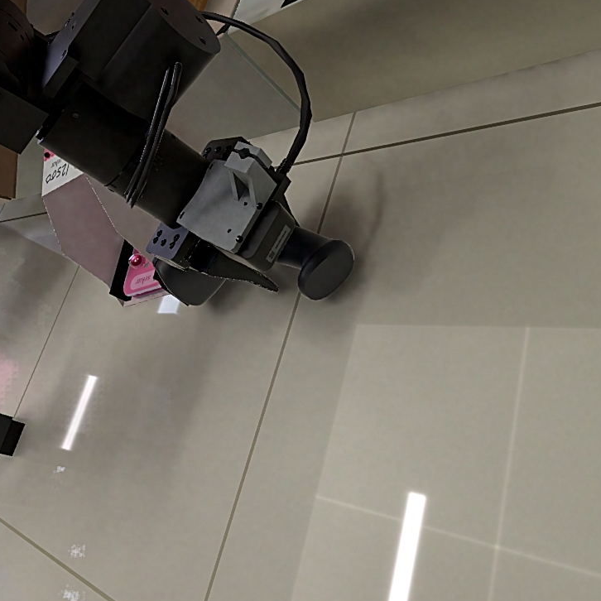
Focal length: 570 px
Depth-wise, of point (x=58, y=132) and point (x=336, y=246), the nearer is point (x=58, y=132).
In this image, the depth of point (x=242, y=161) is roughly 33.4 centimetres.
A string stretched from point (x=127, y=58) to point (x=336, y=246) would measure 18.0 centimetres.
